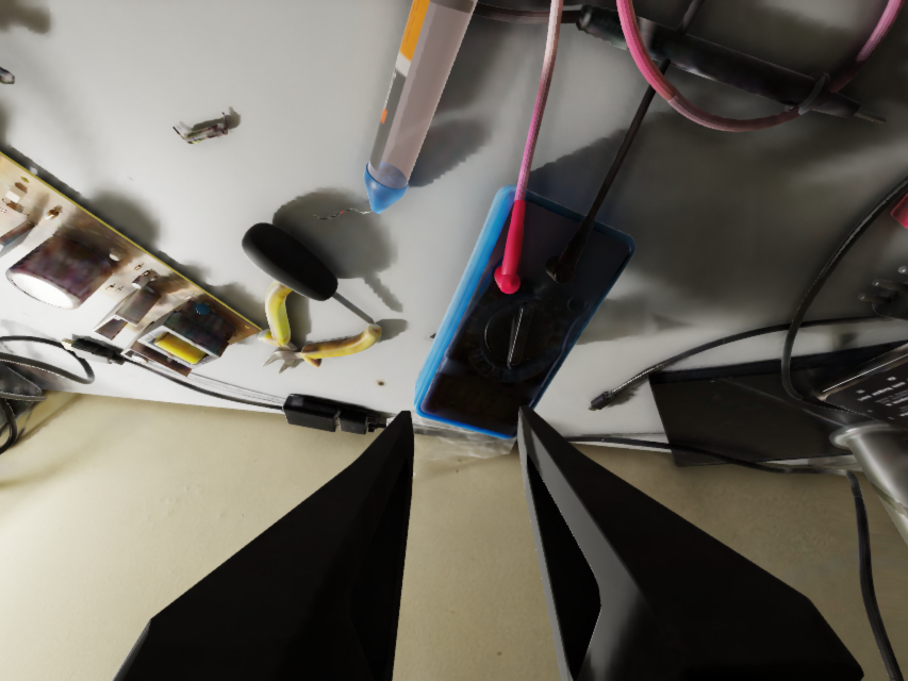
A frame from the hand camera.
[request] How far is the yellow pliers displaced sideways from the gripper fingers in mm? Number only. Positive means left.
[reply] 125
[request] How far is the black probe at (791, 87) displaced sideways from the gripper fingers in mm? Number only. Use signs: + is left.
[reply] -112
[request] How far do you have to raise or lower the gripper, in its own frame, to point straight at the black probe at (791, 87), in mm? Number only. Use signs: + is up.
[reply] 95
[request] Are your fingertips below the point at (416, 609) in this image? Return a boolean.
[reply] False
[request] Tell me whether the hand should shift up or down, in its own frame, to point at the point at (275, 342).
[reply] down
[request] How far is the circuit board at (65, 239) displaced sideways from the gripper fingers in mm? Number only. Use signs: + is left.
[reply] 236
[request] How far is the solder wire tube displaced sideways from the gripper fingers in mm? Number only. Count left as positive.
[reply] 19
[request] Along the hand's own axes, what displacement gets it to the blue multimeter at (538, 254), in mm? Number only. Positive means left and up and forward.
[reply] [-34, 36, 67]
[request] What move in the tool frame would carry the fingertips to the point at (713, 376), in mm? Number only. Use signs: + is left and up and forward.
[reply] [-180, -66, 116]
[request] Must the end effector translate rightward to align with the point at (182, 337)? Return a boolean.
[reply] False
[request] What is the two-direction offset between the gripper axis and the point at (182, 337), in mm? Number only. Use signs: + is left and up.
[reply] [192, -40]
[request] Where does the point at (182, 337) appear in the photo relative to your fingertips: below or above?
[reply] Above
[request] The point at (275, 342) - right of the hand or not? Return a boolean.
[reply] False
